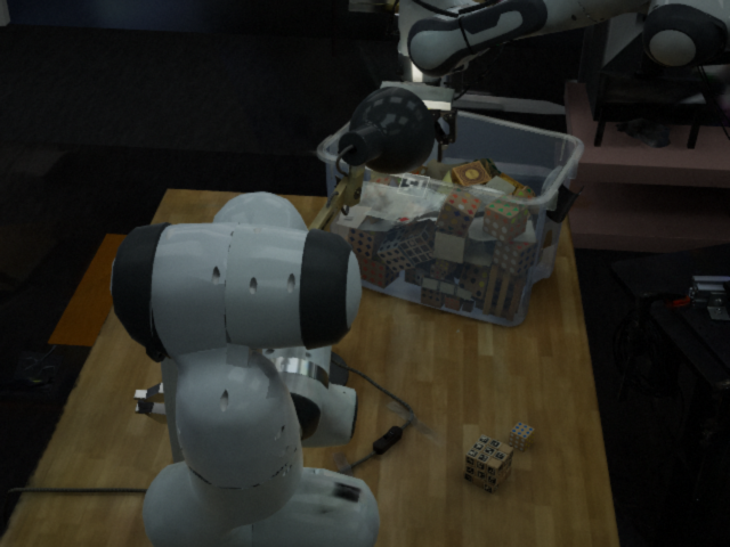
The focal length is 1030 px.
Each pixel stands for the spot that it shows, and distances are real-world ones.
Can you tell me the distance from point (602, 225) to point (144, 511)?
2660mm

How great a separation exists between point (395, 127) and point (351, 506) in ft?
2.621

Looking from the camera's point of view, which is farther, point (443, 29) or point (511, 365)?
point (511, 365)

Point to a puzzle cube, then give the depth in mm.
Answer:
(497, 456), 1573 mm

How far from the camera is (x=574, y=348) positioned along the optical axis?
1.884 m

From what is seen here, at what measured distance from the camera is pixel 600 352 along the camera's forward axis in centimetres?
303.3

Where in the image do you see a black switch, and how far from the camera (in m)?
(391, 440), 1.658 m

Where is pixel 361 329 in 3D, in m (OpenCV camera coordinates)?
(-0.007, 0.106, 1.922)

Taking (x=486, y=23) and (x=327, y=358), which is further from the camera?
(x=486, y=23)

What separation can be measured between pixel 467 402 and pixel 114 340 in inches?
25.87

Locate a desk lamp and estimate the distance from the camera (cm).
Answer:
(388, 144), 169.7 cm

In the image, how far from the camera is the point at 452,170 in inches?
79.43

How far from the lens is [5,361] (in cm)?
296.8

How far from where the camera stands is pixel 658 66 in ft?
6.889

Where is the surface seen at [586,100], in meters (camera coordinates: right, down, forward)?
(0.795, -0.620, 3.676)

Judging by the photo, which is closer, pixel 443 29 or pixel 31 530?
pixel 31 530

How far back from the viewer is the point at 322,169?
154.88 inches

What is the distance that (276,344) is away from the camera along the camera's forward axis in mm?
877

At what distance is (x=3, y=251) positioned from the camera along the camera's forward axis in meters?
3.443

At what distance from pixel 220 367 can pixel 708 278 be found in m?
1.297
